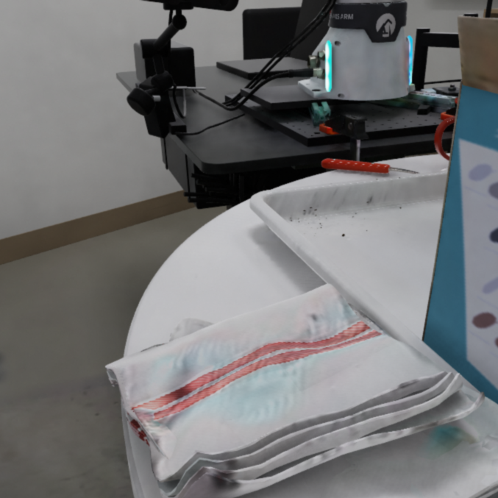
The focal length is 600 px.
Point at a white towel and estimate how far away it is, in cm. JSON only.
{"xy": [337, 385], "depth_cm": 27.9}
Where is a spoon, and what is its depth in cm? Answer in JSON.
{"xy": [378, 169], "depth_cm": 73.2}
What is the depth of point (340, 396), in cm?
27.2
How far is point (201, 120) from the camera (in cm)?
106.7
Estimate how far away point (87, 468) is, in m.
1.342
